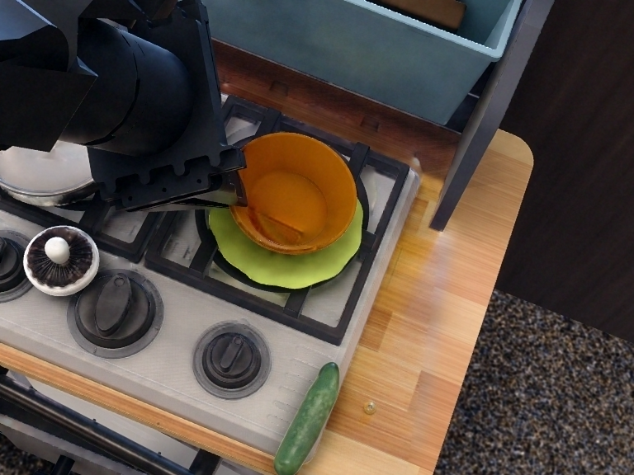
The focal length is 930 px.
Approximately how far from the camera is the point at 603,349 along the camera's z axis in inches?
46.80

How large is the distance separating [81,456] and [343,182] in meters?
0.474

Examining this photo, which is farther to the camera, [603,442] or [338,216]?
[603,442]

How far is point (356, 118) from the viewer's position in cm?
67.0

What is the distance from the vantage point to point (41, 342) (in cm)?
56.8

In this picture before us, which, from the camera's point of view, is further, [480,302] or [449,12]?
[480,302]

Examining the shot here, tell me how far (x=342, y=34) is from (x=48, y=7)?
0.234 meters

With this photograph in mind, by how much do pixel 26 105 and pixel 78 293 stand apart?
27.6cm

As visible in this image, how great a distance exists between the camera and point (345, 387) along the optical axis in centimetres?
58.9

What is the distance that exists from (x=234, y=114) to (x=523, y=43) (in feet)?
0.736

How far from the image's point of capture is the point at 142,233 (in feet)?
1.944

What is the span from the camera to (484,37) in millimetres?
567

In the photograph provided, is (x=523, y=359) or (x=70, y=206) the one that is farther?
(x=523, y=359)

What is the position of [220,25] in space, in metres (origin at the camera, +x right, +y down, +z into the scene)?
(-0.063, -0.138, 0.606)

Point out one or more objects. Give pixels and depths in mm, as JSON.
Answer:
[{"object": "mushroom", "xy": [64, 262], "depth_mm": 565}, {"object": "green vegetable", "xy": [307, 414], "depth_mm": 548}, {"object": "stove knob", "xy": [110, 302], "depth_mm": 560}, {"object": "orange container", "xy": [289, 191], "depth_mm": 584}]

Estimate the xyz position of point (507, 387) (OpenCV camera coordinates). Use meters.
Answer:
(0.237, 0.187, 1.155)

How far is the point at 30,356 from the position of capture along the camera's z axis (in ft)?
1.892

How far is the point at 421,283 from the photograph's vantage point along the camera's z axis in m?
0.623
